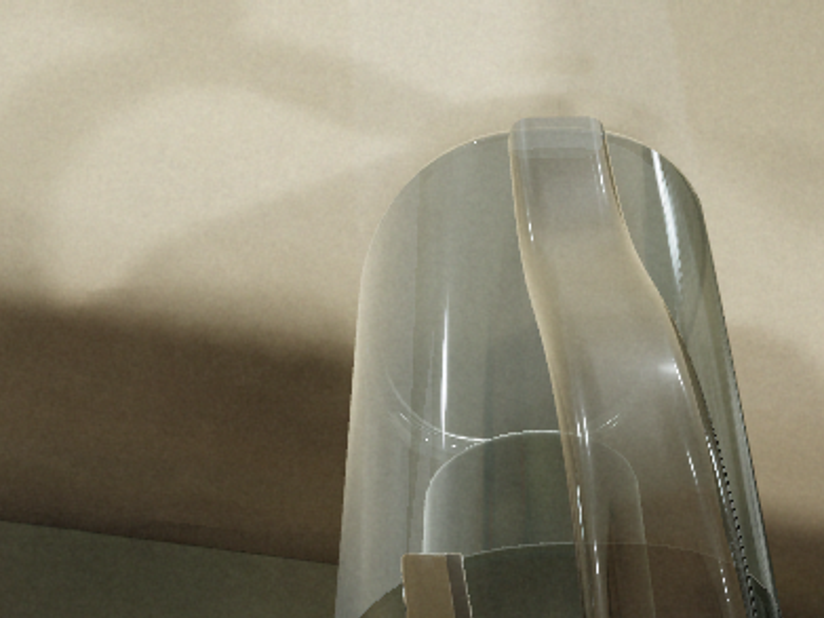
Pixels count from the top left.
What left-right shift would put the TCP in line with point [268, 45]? left 6.6 cm
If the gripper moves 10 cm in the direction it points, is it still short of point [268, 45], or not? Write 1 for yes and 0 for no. 1
